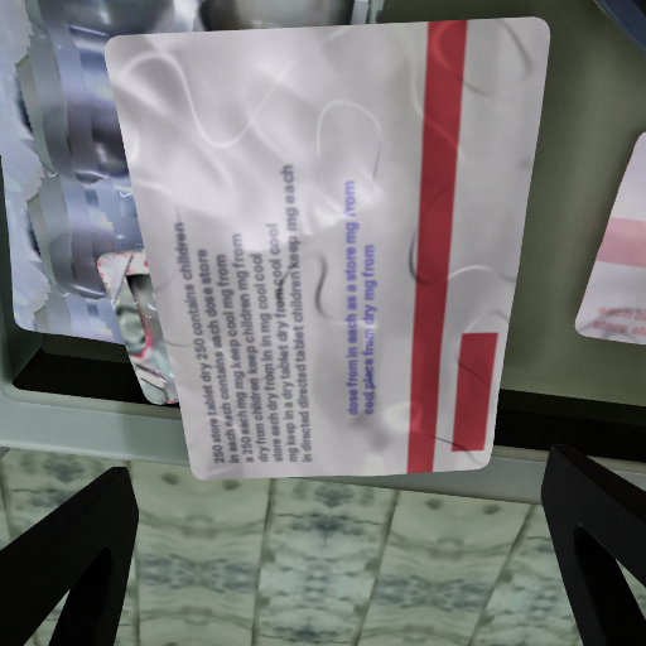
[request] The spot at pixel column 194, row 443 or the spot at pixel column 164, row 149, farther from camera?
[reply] spot at pixel column 194, row 443
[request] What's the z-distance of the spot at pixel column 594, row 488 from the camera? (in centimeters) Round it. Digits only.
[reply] 9
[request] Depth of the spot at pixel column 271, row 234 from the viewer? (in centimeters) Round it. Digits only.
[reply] 10
